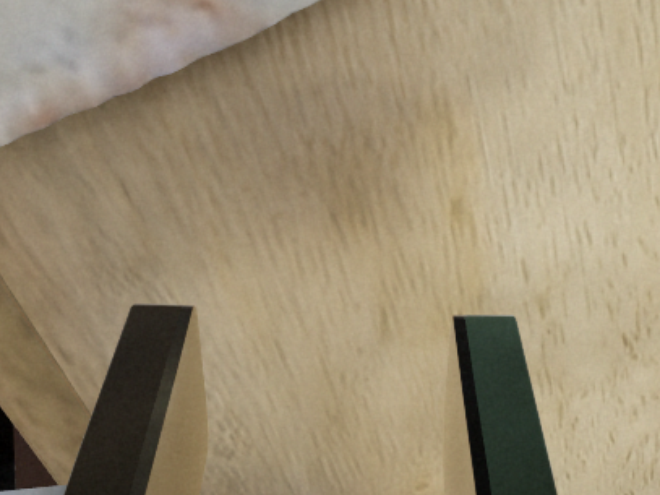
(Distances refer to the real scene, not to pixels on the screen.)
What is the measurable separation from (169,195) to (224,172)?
0.037ft

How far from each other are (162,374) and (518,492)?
0.036 metres

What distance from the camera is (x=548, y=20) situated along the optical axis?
17.8 cm

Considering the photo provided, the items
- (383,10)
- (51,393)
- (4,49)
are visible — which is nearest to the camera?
(4,49)

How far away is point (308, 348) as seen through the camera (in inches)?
8.19

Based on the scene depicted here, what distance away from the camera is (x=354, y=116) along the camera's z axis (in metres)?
0.178

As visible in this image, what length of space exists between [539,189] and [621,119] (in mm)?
23

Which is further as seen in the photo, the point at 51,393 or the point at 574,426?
the point at 574,426

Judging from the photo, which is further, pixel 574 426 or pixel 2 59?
pixel 574 426

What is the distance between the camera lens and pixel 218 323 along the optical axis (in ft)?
0.644

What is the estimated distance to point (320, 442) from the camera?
8.92 inches

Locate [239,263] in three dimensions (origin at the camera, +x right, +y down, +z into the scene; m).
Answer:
(-0.019, 0.003, 0.189)

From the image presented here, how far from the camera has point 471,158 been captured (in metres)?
0.192

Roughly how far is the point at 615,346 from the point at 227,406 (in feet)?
0.337

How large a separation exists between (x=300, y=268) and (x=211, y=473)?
60 millimetres

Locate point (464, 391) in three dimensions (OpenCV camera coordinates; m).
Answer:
(0.013, 0.014, 0.089)

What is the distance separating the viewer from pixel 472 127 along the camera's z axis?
187 mm

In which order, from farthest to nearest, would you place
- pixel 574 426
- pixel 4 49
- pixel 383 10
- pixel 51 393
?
pixel 574 426 → pixel 51 393 → pixel 383 10 → pixel 4 49

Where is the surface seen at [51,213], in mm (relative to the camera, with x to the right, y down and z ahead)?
(-51, -6, 170)

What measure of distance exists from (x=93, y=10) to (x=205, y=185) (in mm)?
42

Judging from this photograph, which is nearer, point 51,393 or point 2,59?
point 2,59

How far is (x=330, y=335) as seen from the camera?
0.208 meters

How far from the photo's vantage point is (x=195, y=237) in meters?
0.182
